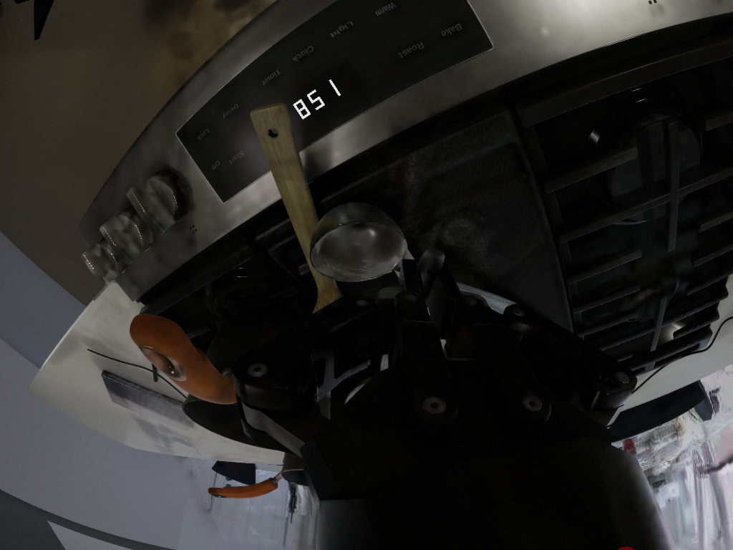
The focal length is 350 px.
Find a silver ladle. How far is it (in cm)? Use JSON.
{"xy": [352, 256], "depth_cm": 28.0}
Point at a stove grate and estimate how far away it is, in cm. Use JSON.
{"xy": [632, 76], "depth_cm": 15.6}
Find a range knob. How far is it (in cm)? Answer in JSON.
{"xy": [121, 230], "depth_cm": 30.8}
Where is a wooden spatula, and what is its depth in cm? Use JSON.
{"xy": [282, 159], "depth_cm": 22.5}
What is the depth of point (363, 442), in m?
0.072
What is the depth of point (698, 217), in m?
0.281
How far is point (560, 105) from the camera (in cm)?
18.4
